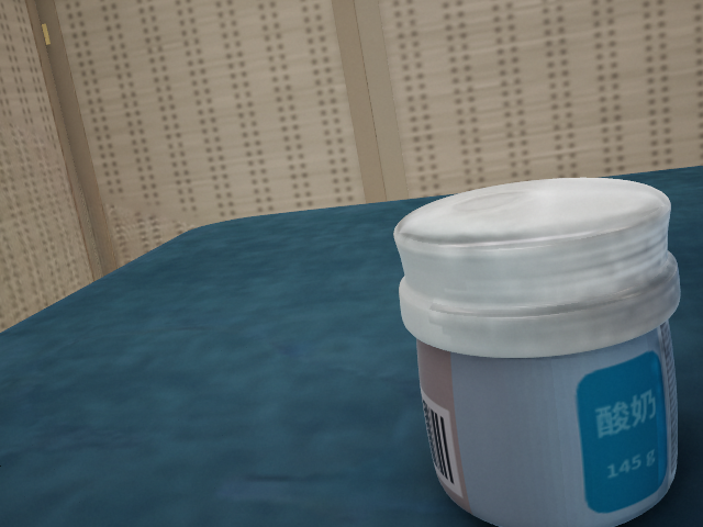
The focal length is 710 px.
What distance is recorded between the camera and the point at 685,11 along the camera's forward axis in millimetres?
926

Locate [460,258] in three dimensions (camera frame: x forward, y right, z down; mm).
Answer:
(164, 25, -1)

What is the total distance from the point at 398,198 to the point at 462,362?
846 mm

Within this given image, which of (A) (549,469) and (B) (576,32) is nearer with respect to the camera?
(A) (549,469)

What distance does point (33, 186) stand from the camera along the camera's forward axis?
96.9 cm

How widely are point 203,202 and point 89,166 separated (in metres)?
0.200

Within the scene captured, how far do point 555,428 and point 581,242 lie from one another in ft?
0.150

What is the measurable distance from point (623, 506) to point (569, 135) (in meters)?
0.868

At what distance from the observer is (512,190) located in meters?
0.194

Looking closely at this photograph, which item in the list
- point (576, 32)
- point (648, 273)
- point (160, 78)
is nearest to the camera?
point (648, 273)

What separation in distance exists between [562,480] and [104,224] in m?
1.075

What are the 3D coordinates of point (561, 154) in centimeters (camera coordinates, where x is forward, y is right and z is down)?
(98.6, 29.1, -15.1)

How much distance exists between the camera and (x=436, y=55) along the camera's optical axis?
0.960 meters

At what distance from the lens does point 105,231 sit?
114.6 cm

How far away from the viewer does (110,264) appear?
3.809 feet

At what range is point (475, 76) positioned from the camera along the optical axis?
37.97 inches

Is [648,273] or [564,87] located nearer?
[648,273]

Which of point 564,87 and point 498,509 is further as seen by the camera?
point 564,87

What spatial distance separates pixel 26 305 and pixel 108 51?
40.6 centimetres

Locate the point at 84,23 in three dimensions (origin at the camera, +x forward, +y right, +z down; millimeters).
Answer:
(1057, -397, -356)

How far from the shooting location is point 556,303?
0.160 m

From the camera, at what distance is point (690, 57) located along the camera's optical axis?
941 mm

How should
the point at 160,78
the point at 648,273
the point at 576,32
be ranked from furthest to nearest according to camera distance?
the point at 160,78
the point at 576,32
the point at 648,273
